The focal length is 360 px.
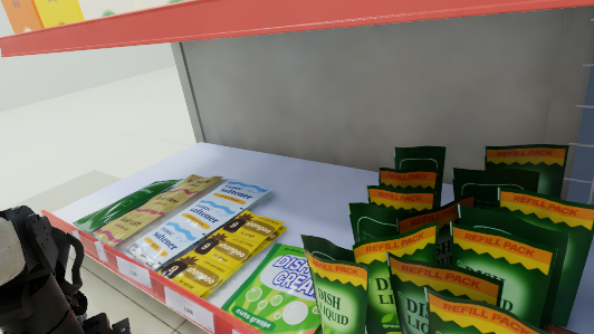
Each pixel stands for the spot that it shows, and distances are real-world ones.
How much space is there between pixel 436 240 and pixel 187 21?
0.33 m

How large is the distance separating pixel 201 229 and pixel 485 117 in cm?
53.0

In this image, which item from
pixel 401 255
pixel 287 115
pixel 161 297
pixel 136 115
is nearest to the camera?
pixel 401 255

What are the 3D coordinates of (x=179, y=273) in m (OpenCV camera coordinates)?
(-0.177, 0.159, 0.543)

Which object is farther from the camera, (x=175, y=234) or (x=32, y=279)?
(x=175, y=234)

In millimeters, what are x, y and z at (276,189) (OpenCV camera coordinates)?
(-45, 47, 771)

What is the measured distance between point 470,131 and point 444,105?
2.50 inches

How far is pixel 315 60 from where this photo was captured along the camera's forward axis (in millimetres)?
764

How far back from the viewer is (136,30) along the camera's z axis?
40.7 centimetres

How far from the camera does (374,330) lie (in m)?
0.38

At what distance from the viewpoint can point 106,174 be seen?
4.154ft

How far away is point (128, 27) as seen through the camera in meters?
0.41

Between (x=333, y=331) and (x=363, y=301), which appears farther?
(x=333, y=331)

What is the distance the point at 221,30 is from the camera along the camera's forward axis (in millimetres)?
328

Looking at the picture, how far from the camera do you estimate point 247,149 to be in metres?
1.02

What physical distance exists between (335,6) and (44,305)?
0.39 meters

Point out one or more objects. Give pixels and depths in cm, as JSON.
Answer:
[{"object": "green packet", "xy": [126, 206], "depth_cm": 74.5}, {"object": "red shelf edge rail", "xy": [220, 323], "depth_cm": 46.4}, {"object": "yellow shampoo sachet strip", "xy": [232, 255], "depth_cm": 56.8}]

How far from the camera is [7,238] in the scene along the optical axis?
29.0cm
